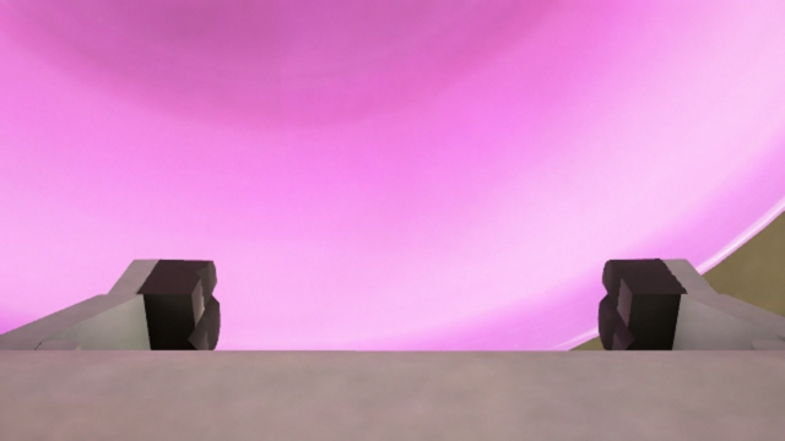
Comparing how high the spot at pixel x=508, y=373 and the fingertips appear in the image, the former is lower.
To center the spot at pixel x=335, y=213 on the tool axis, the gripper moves 2.1 cm to the left and 1.8 cm down.
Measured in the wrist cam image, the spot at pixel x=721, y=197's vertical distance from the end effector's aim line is 0.2 cm up.
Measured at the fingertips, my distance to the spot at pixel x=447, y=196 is 9.4 cm.
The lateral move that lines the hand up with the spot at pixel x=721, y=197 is 8.0 cm to the right.
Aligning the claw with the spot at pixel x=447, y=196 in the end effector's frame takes 1.4 cm to the right and 1.4 cm down.
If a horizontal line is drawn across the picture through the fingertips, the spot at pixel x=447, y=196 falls above it.
